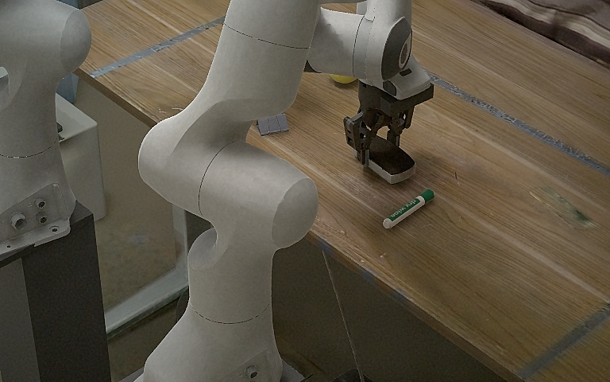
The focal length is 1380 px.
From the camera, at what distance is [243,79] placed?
165.8cm

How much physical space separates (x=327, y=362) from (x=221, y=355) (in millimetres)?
1385

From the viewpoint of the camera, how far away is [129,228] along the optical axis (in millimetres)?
3579

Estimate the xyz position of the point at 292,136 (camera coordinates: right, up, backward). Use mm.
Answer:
(-21, 95, -2411)

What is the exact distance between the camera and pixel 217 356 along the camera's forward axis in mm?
1833

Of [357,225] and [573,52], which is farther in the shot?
[573,52]

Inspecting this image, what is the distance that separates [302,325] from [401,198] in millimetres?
1081

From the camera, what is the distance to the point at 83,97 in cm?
406.1

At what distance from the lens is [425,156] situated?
236.7 cm

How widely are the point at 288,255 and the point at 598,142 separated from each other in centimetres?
125.2

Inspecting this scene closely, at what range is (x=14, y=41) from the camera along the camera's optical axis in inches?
77.81

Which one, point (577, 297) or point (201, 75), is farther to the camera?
point (201, 75)

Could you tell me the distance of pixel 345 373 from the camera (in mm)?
3058

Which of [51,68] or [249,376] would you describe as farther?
[51,68]

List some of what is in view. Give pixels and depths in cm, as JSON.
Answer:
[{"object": "green marker pen", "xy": [422, 199], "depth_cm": 224.6}, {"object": "whiteboard eraser", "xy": [393, 161], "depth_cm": 230.1}]

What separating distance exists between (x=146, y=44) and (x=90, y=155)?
0.87 metres

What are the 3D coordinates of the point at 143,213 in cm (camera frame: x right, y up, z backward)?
(-42.5, -5.9, -362.9)

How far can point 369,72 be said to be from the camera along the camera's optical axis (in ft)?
6.83
